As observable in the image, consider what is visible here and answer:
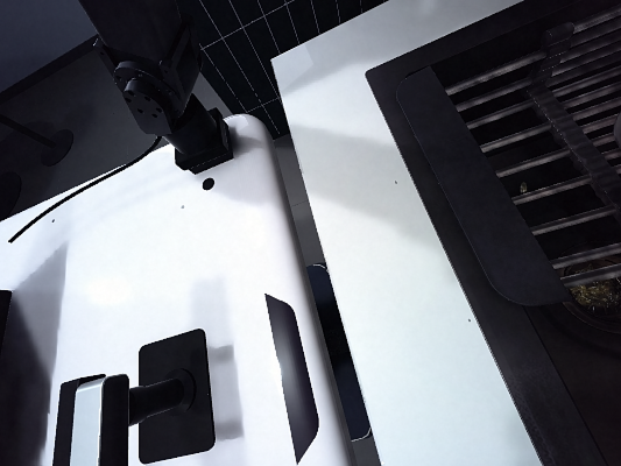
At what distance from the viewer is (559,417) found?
0.152 m

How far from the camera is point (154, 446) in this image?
0.835ft

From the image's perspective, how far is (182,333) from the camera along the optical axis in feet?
0.936

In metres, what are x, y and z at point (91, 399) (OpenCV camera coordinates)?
(-0.142, 0.107, 0.166)

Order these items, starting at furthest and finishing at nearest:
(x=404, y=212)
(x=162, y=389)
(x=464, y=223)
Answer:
(x=162, y=389) → (x=404, y=212) → (x=464, y=223)

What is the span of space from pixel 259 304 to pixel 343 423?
136 millimetres

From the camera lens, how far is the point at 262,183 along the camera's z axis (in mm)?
329

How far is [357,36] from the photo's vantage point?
286 millimetres

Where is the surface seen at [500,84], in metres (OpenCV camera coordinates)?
(0.205, -0.161, 0.292)

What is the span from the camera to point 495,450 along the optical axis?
15.7 centimetres

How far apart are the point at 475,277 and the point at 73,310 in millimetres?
460

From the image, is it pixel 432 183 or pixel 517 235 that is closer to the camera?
pixel 517 235

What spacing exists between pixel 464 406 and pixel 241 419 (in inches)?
7.53

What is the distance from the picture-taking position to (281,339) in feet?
0.855

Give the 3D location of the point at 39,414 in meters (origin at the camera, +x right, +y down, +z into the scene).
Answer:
(-0.323, 0.215, 0.305)

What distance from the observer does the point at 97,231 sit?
376 millimetres

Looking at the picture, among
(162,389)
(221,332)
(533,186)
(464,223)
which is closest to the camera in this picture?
(464,223)

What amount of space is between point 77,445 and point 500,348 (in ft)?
0.882

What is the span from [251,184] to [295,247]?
100 millimetres

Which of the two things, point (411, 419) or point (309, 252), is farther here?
point (309, 252)

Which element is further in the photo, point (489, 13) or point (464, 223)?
point (489, 13)

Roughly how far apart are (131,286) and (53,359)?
13.4cm

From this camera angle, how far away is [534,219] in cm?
37.7
